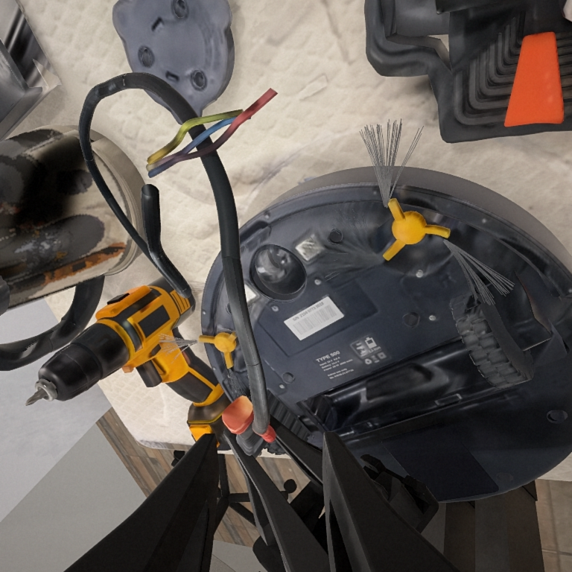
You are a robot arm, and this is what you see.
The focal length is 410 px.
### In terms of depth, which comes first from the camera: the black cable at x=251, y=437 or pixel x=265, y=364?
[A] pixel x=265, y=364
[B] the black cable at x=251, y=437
[B] the black cable at x=251, y=437

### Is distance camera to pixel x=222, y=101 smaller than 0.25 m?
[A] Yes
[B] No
[B] No

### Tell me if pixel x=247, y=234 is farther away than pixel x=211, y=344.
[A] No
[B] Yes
[A] No

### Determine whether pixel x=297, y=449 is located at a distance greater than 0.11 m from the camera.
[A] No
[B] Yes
[B] Yes

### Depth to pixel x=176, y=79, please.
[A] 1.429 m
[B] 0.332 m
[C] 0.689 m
[B] 0.332 m

